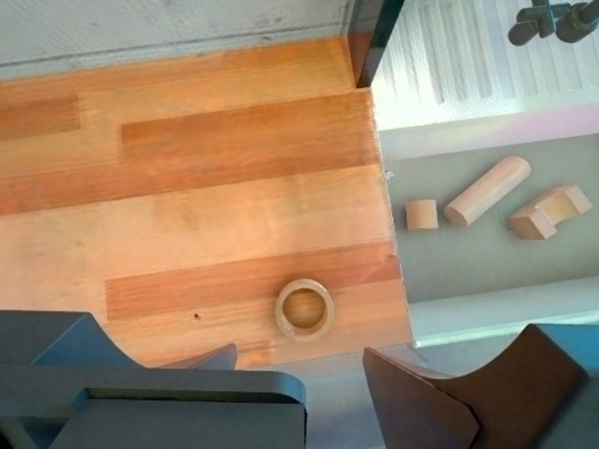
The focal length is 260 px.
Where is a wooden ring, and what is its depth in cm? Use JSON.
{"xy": [311, 334], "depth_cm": 18.1}
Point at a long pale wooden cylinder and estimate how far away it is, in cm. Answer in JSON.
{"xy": [483, 190], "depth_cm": 26.9}
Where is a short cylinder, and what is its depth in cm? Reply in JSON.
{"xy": [417, 210], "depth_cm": 26.9}
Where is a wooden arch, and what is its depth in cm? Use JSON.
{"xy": [537, 210], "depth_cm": 26.5}
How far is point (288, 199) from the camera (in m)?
0.204
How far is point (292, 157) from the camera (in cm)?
20.6
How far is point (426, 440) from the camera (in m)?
0.081
